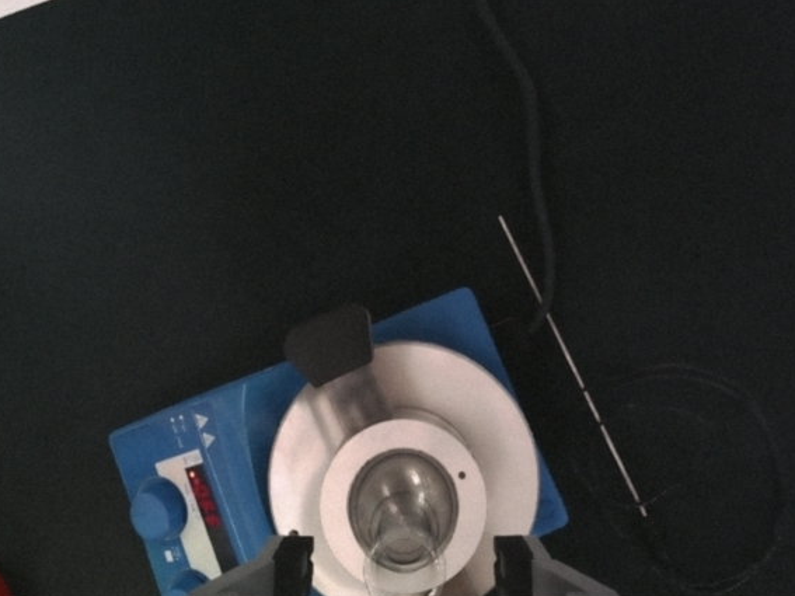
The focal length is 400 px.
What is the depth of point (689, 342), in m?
0.31
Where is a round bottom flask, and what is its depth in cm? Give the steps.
Position in the image: (422, 498)
Edge pixels: (350, 524), (457, 524)
Size in pixels = 457 − 350 = 107 px
True size ≈ 4.5 cm
Distance from the camera = focal length × true size / size in pixels = 400 × 4.5 / 107 = 16.8 cm
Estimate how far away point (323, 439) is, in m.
0.21
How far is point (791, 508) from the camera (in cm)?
29.9
